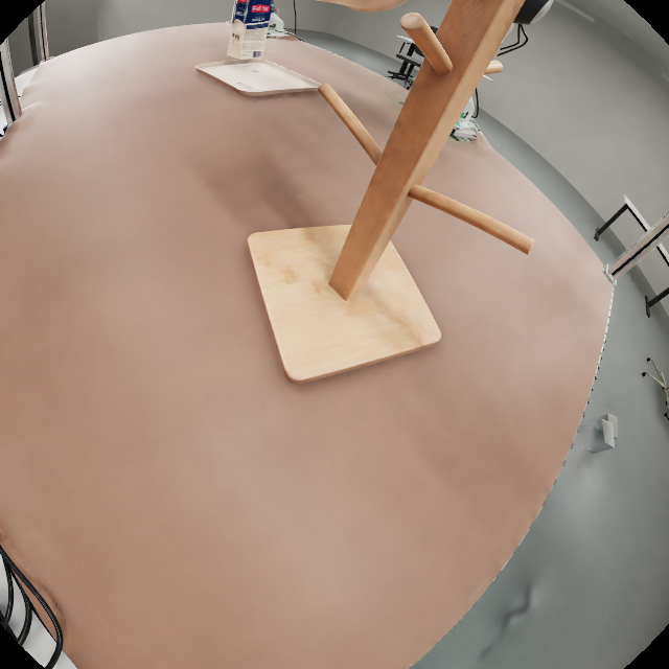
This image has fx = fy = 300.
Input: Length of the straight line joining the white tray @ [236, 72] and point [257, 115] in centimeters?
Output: 31.3
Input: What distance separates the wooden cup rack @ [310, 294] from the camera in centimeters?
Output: 27.3
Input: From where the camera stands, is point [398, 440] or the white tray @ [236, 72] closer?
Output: point [398, 440]
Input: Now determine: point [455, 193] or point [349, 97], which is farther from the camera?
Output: point [349, 97]
